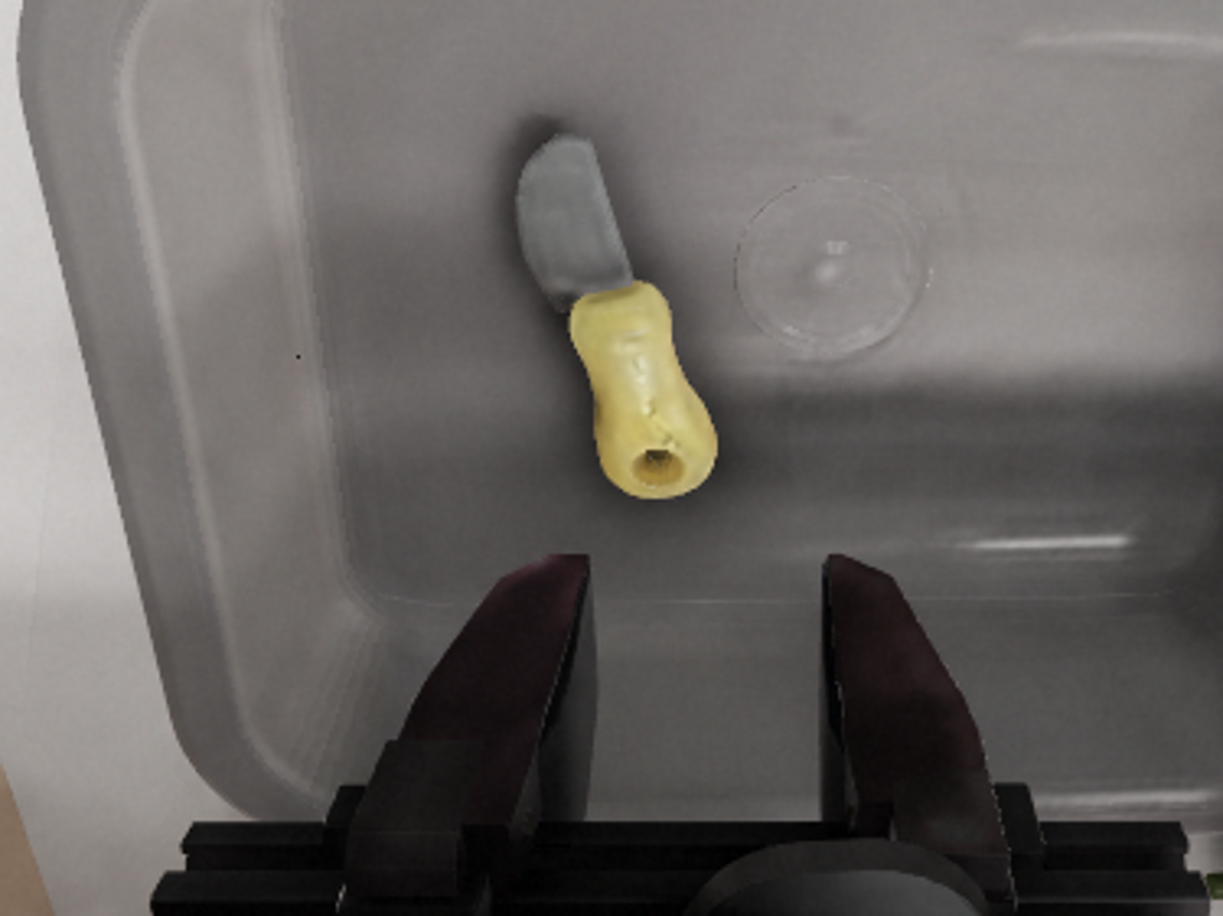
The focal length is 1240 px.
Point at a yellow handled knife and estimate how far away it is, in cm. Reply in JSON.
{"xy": [663, 458], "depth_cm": 23.8}
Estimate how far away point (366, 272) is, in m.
0.22
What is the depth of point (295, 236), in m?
0.21
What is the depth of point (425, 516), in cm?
25.0
